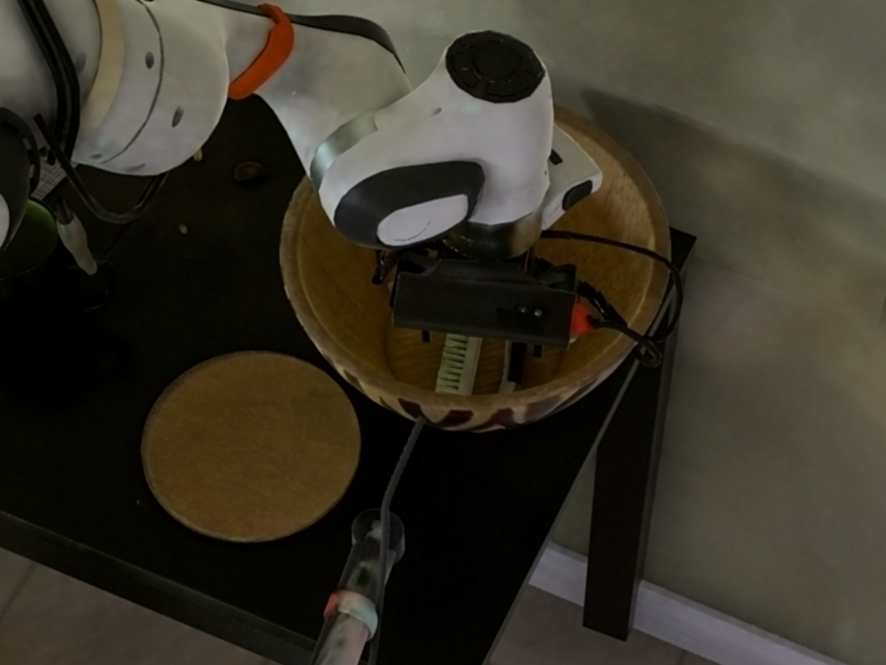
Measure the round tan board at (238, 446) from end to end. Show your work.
True size ≈ 18.3 cm
Endpoints: (140, 446), (360, 446)
Size in pixels = 360 − 140 = 220 px
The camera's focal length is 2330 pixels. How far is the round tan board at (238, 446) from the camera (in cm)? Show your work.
Depth = focal length × true size ÷ size in pixels = 2330 × 18.3 ÷ 220 = 193.8 cm
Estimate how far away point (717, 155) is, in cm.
194.2
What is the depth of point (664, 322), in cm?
210.8
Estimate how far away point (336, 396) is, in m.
1.963
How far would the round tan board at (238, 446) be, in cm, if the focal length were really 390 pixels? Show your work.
Depth = focal length × true size ÷ size in pixels = 390 × 18.3 ÷ 220 = 32.4 cm
